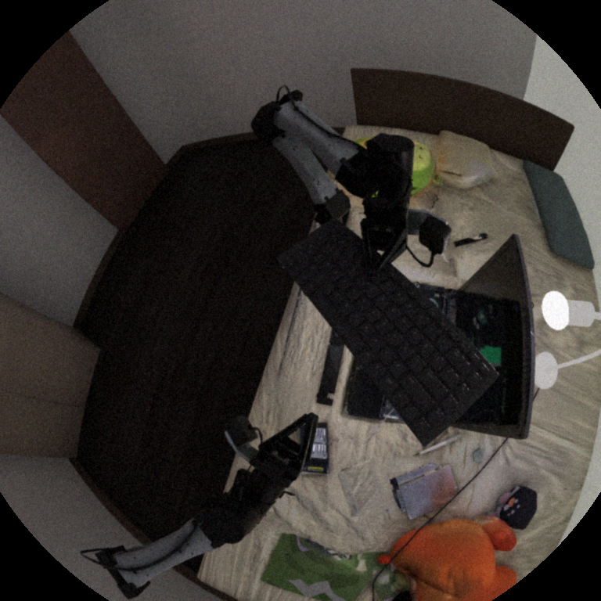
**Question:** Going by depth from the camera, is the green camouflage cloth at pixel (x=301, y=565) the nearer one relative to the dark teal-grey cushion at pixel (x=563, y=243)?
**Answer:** Yes

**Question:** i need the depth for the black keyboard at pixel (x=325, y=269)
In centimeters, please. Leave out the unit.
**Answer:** 35.0

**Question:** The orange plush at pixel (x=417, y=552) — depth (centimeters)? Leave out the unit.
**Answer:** 28.7

